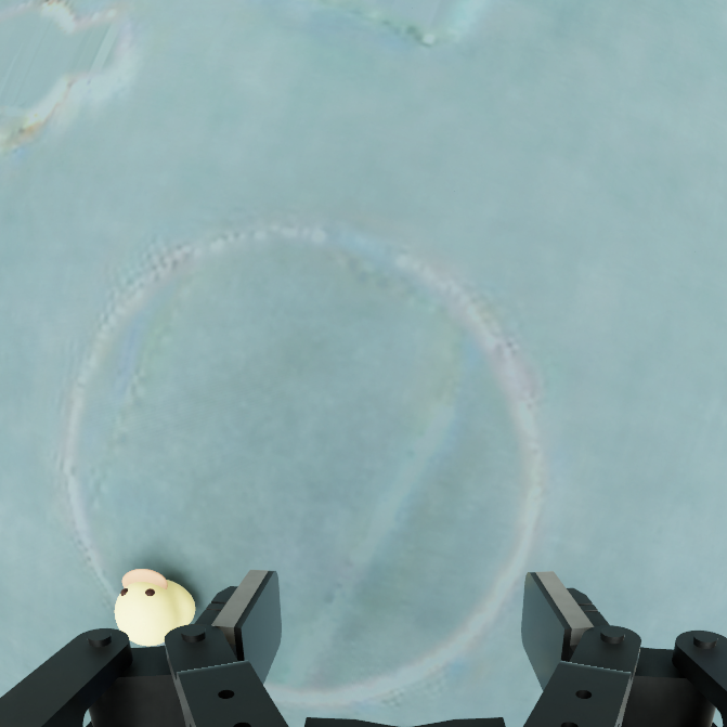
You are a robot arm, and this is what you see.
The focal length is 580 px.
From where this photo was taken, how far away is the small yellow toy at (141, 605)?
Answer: It's roughly 213 mm from the lens.
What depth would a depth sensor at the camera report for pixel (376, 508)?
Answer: Maybe 238 mm.
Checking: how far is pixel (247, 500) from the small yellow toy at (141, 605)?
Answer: That's roughly 65 mm.
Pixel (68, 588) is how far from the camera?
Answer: Somewhere near 248 mm.
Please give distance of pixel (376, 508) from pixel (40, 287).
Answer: Looks like 188 mm.
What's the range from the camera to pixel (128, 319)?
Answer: 242 mm.
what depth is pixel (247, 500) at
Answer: It's about 241 mm away.
